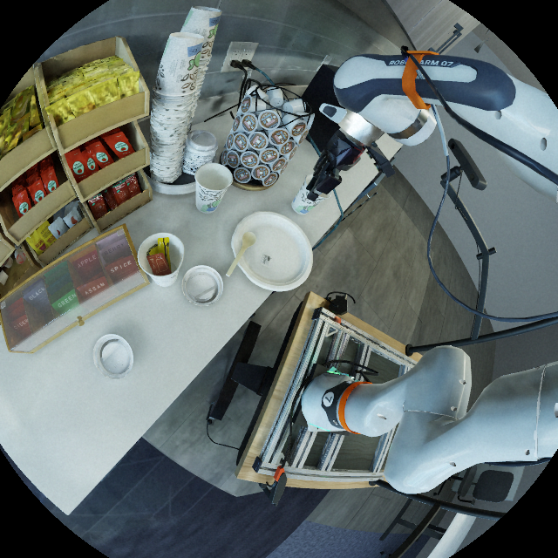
What's the camera-distance offset of the spoon near (249, 237) beyond the coffee pod holder near (259, 123)?
(A) 15.5 centimeters (B) 8.0 centimeters
A
What's the length of the vector from the spoon near (249, 237) to the coffee pod holder near (259, 123)?
(A) 28.7 centimeters (B) 42.3 centimeters
A
the white lid near (112, 364) further from lens than the wooden tea box near (45, 303)
(A) Yes (B) No
A
What is the distance between the wooden tea box near (45, 303) and the white plate near (273, 230), measured point to point?
(A) 92.4 centimeters (B) 35.9 centimeters (C) 148.3 centimeters (D) 57.6 centimeters
D
Say which is more distant from the camera: the spot at (359, 416) or the spot at (363, 240).
(A) the spot at (363, 240) (B) the spot at (359, 416)
A
Tell me: the spot at (225, 89) or the spot at (398, 127), which is nearer the camera?
(A) the spot at (398, 127) (B) the spot at (225, 89)
A
What depth does the camera see the white plate near (273, 230) at?
(A) 61.2 centimeters (B) 129.4 centimeters (C) 28.9 centimeters
A
